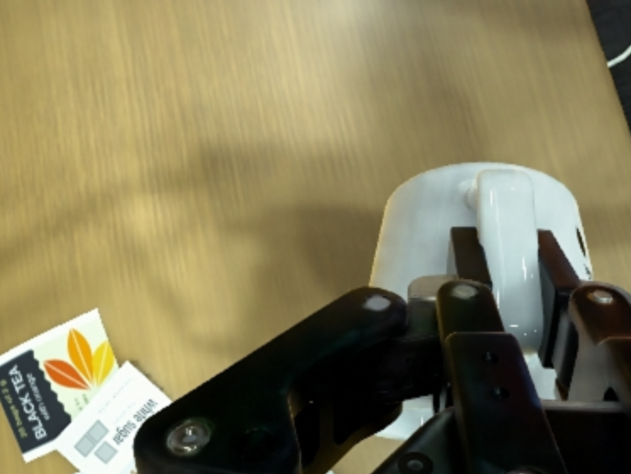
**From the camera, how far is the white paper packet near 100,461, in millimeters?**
About 303 millimeters

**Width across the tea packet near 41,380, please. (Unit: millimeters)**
About 64 millimeters

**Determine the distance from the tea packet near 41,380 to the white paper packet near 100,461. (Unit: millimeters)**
About 53 millimeters

